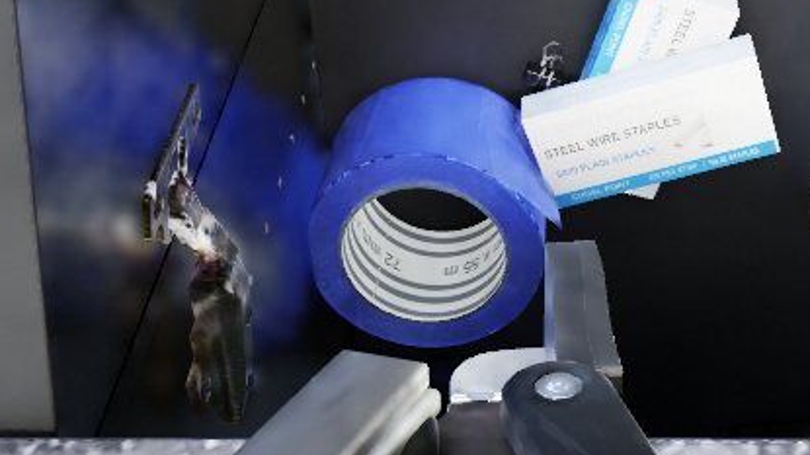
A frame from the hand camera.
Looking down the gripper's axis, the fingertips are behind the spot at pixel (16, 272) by 2.8 inches.
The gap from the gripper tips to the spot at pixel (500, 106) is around 17.5 inches.
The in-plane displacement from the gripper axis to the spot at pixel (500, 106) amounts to 1.3 inches left and 4.2 inches down.
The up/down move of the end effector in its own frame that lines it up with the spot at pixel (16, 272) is 1.1 inches down.
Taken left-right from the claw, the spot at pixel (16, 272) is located 5.1 inches left.
